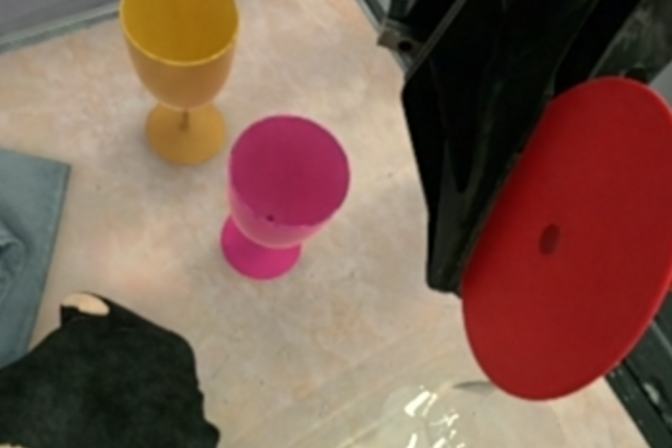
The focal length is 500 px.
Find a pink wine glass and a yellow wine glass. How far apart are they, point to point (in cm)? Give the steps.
Pink wine glass: pixel (273, 199), depth: about 42.7 cm
Yellow wine glass: pixel (199, 31), depth: about 41.9 cm
Difference in the image plane: about 15.2 cm
Depth difference = 42.7 - 41.9 = 0.8 cm
Distance = sqrt(difference in the image plane^2 + depth difference^2) = sqrt(15.2^2 + 0.8^2) = 15.2 cm
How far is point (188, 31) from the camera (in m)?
0.421
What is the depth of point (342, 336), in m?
0.475
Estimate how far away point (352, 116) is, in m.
0.547
